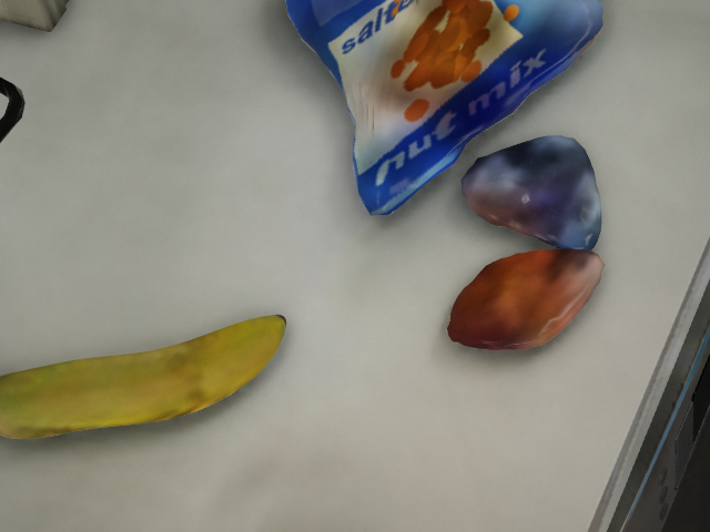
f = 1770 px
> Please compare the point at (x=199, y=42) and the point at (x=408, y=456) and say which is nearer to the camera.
point at (x=408, y=456)
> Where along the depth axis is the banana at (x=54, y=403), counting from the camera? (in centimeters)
88.7
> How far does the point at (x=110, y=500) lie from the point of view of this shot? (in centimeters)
88.8
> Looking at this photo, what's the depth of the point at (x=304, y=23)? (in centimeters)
102.4
